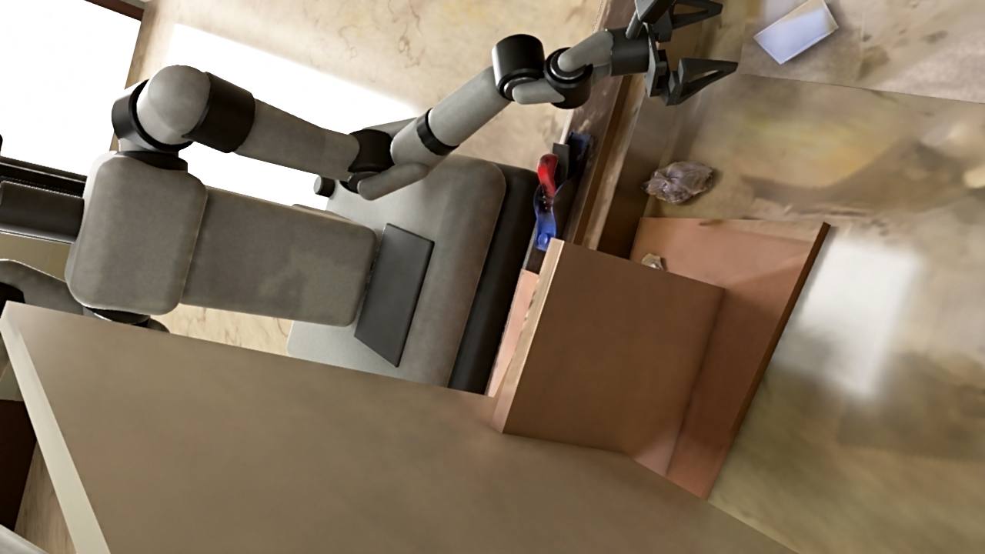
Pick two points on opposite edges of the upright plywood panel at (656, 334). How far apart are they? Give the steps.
True size ≈ 31.8 cm
Endpoints: (617, 452), (695, 218)
Size in pixels = sqrt((695 - 617)^2 + (452 - 218)^2) = 247 px
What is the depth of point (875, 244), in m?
0.751
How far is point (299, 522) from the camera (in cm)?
34.4
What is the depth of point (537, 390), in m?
0.705
